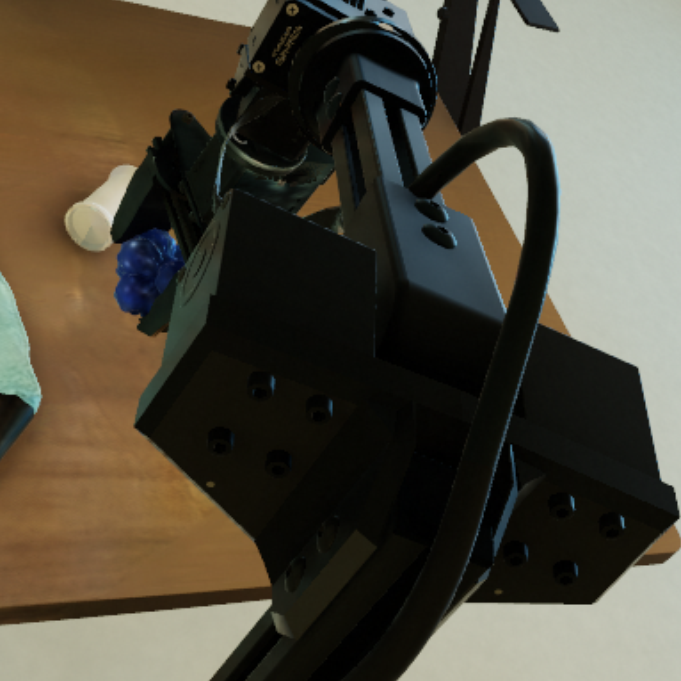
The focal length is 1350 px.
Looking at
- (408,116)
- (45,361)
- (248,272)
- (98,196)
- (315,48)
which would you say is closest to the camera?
(248,272)

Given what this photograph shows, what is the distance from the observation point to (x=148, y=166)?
60.1 cm

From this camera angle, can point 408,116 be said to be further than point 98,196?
No

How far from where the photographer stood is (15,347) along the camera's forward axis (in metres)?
0.665

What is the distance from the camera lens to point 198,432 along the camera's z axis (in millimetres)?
255

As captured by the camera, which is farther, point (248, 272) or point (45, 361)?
point (45, 361)

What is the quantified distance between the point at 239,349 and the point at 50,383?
0.442m

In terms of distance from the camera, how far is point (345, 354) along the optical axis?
0.252 meters

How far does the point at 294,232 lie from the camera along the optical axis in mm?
275

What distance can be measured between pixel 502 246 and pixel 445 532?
0.721 m

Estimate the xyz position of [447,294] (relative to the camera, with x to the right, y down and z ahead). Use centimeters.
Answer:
(2.2, -1.0, 28.3)

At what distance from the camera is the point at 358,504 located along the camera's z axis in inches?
9.75

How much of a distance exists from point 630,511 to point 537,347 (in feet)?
0.138

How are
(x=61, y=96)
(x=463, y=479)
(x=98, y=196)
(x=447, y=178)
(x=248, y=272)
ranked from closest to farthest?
1. (x=463, y=479)
2. (x=248, y=272)
3. (x=447, y=178)
4. (x=98, y=196)
5. (x=61, y=96)

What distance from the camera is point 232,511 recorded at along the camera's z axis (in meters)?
0.269

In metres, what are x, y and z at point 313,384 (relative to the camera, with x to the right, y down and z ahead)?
(-0.005, 0.008, 0.246)

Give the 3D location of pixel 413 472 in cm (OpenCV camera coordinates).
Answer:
(1.3, 2.4, 24.9)

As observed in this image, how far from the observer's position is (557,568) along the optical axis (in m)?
0.275

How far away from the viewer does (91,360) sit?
688 millimetres

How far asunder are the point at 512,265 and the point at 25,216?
353 mm

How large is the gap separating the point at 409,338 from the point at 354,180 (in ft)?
0.364

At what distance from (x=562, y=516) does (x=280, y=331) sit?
66 millimetres

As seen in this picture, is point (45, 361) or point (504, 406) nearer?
point (504, 406)
